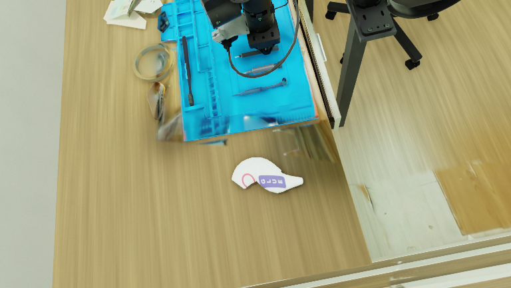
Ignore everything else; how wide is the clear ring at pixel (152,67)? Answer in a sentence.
Edge to edge, the clear ring at pixel (152,67) spans 10.9 centimeters.
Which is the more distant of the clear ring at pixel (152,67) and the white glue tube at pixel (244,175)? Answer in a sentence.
In terms of distance to the camera, between the clear ring at pixel (152,67) and the white glue tube at pixel (244,175) the larger belongs to the clear ring.
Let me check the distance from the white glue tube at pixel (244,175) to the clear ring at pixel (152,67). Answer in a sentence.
The segment joining the white glue tube at pixel (244,175) and the clear ring at pixel (152,67) has a length of 38.3 centimeters.
